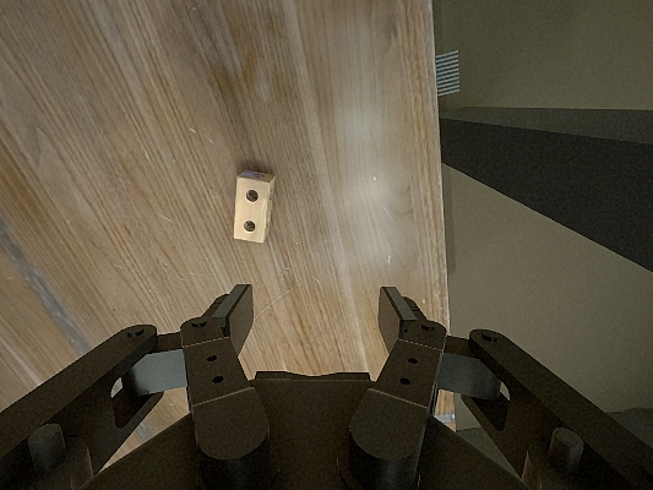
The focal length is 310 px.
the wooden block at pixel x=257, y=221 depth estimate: 29.2 cm
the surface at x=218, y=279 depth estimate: 35.4 cm
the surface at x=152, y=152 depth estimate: 29.6 cm
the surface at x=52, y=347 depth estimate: 40.0 cm
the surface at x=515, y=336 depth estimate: 148.6 cm
